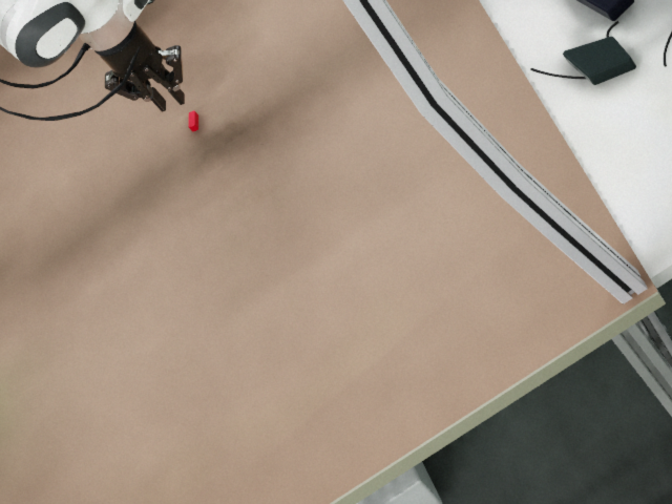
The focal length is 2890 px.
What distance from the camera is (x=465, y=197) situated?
13.621ft

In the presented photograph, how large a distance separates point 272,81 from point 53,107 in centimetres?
42.6

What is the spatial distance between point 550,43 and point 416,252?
384 millimetres

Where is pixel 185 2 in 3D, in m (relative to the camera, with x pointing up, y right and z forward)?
(0.405, -0.245, 4.698)

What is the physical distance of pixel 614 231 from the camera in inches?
156.69

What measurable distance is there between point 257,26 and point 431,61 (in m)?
0.36

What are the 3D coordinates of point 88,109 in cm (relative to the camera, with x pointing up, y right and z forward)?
(21.3, -37.1, 433.5)

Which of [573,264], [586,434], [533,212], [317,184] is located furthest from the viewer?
[586,434]

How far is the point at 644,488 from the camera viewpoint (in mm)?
4624

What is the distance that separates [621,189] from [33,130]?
112.2 centimetres

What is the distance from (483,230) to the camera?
409.9cm

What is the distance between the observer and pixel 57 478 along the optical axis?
423.4 cm

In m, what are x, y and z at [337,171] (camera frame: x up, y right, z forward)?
(0.120, 0.002, 4.309)

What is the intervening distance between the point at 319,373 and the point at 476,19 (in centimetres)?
62.2

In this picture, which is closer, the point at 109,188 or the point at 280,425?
the point at 280,425

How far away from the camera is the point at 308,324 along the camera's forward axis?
416.2 centimetres

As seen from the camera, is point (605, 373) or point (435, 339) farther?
point (605, 373)

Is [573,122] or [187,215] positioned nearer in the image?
[573,122]

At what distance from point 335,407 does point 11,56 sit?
1.10m

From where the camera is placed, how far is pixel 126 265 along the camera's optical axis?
4.42m

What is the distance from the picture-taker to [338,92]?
4.40 meters

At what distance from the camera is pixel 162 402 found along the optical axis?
4.22 meters

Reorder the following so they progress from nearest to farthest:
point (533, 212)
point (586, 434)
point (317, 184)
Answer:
point (533, 212) < point (317, 184) < point (586, 434)
